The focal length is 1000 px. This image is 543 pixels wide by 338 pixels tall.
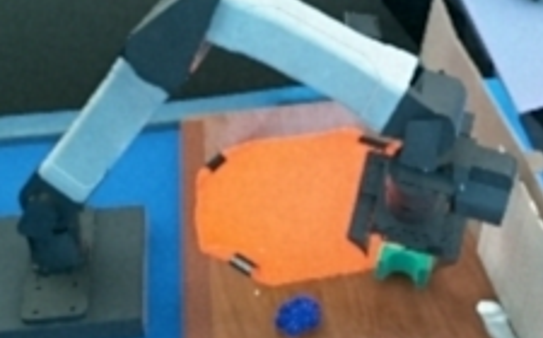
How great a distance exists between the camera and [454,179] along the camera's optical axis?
93.1cm

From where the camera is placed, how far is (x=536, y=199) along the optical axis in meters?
1.025

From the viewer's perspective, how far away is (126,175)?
4.615ft

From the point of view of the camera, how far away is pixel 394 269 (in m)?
1.169

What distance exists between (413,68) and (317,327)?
1.099 ft

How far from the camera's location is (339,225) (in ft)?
4.097

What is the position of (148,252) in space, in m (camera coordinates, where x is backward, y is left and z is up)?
(-1.269, 0.153, -0.105)

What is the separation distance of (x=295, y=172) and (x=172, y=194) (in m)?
0.169

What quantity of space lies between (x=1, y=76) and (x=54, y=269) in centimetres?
57.5

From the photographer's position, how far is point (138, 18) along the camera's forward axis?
179.6 centimetres

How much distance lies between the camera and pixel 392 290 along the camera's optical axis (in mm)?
1150

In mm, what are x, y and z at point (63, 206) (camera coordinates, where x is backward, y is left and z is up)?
(-1098, 220, -41)

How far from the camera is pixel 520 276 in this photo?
1.061m

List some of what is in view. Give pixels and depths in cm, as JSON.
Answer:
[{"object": "leaning pale board", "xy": [532, 278], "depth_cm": 102.6}, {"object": "blue toy grapes", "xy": [298, 322], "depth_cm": 109.6}]
